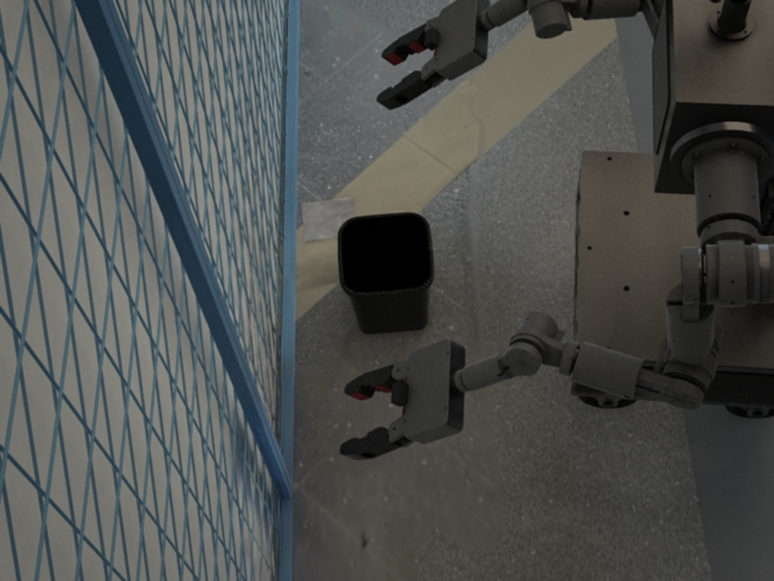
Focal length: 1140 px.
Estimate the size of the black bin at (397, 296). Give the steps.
Physical size ≈ 29.6 cm
Edges: (382, 214), (391, 332)
Apparent size = √((391 - 382)² + (332 - 214)²) = 118 px
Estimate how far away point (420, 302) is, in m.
2.657
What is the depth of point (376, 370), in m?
2.247
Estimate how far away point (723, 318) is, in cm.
228.9
